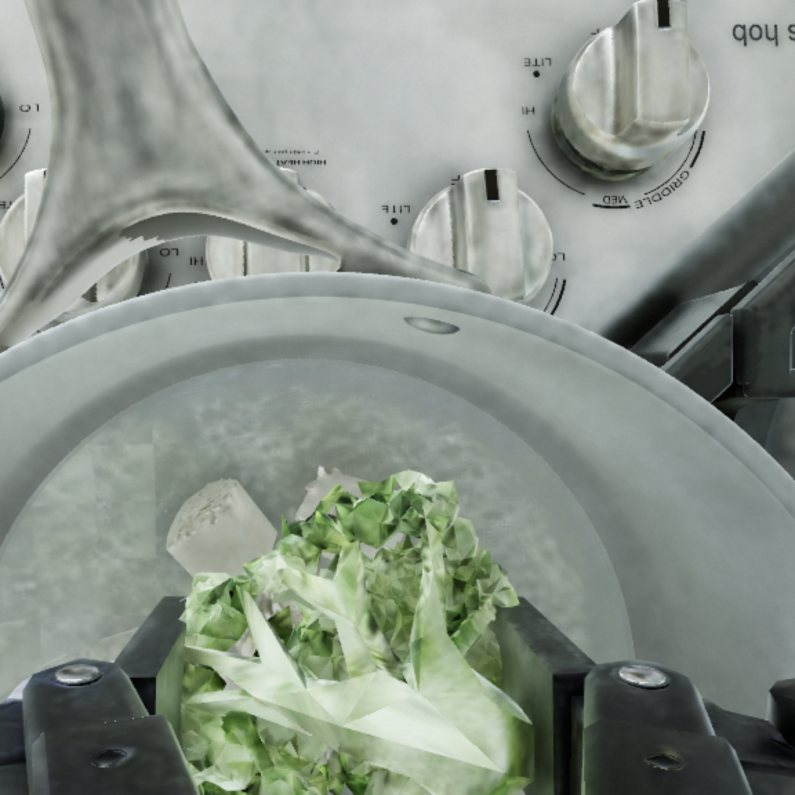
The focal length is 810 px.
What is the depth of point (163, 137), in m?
0.13
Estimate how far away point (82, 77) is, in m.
0.13
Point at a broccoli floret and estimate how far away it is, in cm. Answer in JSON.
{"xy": [429, 721], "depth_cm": 10.8}
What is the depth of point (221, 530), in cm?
20.7
